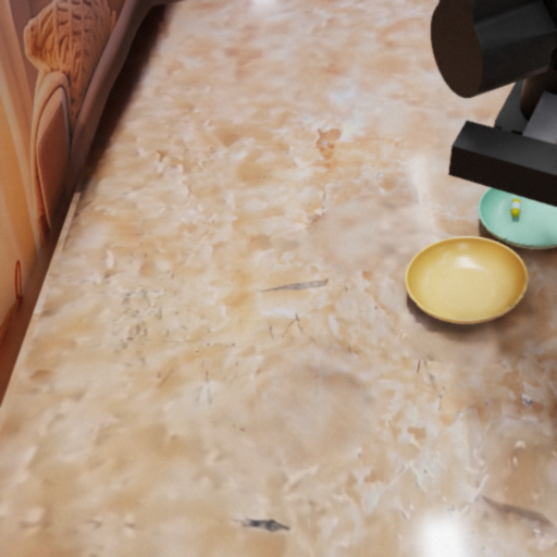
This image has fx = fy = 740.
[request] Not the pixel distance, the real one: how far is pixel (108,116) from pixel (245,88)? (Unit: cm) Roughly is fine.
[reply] I get 18cm.
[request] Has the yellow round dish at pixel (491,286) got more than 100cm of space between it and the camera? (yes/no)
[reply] No.
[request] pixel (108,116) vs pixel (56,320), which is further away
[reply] It would be pixel (108,116).
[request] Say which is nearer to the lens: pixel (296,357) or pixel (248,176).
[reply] The nearer one is pixel (296,357).
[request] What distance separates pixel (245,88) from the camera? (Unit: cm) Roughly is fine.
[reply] Somewhere near 94cm.
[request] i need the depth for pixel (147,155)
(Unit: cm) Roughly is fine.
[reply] Somewhere near 87cm.
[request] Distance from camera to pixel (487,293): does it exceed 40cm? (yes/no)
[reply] Yes.
